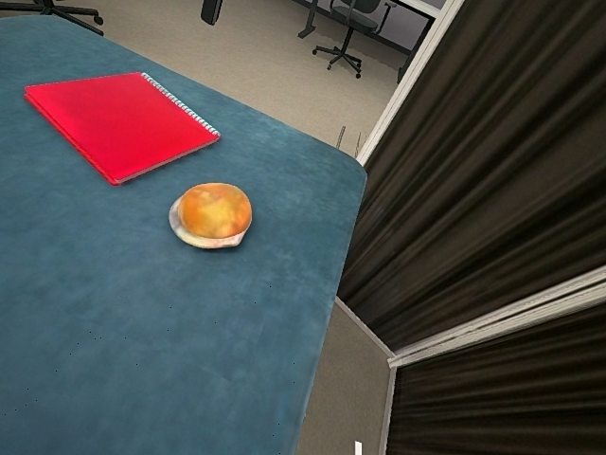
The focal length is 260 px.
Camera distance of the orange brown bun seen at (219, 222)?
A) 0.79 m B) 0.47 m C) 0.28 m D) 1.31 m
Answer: C) 0.28 m
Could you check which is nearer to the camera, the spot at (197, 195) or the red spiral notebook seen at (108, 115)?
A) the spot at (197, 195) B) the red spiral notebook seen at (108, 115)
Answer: A) the spot at (197, 195)
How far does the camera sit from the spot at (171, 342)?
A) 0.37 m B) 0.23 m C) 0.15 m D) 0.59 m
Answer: B) 0.23 m
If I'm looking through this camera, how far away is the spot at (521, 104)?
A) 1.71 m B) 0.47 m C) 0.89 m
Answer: B) 0.47 m
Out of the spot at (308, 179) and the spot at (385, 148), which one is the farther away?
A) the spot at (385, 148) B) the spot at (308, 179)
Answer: A) the spot at (385, 148)
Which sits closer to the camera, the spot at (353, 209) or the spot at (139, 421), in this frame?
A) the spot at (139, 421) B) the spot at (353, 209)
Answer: A) the spot at (139, 421)
